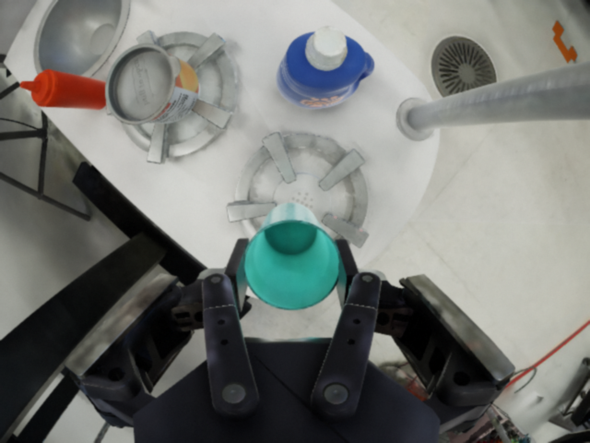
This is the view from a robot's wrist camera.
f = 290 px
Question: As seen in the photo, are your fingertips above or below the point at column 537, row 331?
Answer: above

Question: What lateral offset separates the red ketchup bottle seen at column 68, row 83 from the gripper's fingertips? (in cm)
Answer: left: 21 centimetres

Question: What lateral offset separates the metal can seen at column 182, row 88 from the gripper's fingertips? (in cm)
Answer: left: 9 centimetres

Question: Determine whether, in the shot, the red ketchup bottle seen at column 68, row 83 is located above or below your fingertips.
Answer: above

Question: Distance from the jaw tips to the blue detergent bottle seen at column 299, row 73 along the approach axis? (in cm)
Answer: approx. 6 centimetres

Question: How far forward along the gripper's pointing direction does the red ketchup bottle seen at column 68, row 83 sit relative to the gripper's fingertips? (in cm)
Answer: approx. 8 centimetres

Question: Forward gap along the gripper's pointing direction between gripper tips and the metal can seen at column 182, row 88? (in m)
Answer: approx. 0.09 metres

